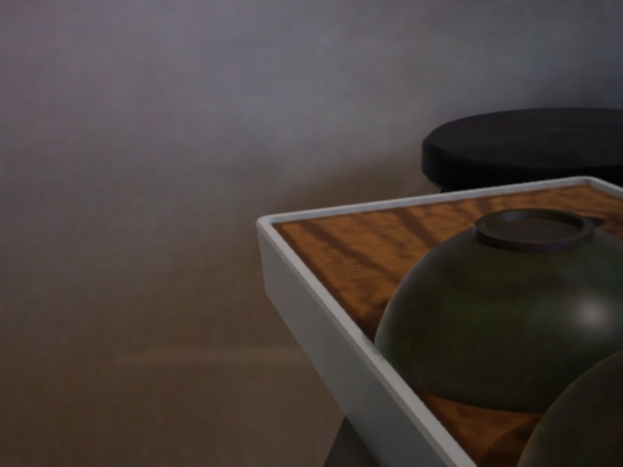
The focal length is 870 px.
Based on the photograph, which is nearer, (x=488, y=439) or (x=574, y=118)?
(x=488, y=439)

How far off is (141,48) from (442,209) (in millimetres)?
393

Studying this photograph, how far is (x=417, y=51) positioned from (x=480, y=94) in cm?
5.4

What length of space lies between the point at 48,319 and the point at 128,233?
0.403 feet

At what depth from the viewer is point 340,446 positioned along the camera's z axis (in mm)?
238

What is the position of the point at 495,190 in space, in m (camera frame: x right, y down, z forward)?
(0.078, -0.018, 0.368)

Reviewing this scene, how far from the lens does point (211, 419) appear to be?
0.76 meters

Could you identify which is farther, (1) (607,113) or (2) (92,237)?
(2) (92,237)

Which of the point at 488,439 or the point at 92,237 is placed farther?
the point at 92,237

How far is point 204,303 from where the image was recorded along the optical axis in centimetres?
72.5

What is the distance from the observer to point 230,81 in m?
0.66

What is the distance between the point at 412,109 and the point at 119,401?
14.82 inches

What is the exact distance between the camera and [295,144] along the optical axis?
0.66 m

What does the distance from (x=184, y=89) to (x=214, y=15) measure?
0.06 metres

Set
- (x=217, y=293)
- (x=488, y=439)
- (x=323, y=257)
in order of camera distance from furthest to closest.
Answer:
(x=217, y=293) → (x=323, y=257) → (x=488, y=439)

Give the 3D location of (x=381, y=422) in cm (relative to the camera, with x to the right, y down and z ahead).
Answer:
(1.7, 4.8, 21.8)

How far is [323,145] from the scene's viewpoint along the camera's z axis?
25.78 inches

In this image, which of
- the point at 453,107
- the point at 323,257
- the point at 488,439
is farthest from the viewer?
the point at 453,107

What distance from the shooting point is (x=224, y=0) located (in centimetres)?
64.1

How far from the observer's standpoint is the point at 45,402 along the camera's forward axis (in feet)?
2.63

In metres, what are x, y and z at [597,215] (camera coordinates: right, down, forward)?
(0.110, -0.007, 0.333)

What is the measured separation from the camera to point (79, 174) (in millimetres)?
719

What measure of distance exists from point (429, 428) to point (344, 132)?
0.48 m
